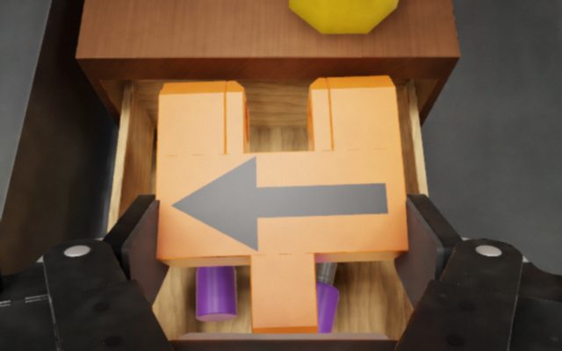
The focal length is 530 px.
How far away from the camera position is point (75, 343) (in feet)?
0.21

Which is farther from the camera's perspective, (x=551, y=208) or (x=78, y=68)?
(x=551, y=208)

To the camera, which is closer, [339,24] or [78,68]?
[339,24]

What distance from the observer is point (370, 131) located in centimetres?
13.9

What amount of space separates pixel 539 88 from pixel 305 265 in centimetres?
16.6

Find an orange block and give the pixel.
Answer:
(349, 208)

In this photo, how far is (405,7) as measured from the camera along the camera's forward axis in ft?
0.52

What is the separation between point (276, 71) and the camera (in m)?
0.16

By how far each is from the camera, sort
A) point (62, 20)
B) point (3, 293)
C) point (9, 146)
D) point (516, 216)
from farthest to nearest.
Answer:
point (516, 216), point (62, 20), point (9, 146), point (3, 293)

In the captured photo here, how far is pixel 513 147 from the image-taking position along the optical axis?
22.7 cm

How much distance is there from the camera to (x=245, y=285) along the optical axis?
19.4 centimetres

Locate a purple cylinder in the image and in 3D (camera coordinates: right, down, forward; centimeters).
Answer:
[216, 305], at (-2.1, 4.3, 17.6)

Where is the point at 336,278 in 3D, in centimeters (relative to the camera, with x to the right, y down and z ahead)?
(2.1, 3.8, 19.5)

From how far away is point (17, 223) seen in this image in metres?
0.15

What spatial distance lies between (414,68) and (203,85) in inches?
2.44

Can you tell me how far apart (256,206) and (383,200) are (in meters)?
0.03

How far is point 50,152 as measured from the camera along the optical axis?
0.555 ft

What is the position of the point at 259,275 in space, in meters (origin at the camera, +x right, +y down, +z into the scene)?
(-0.005, 0.025, 0.130)

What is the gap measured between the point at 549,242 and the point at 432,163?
2.17 inches
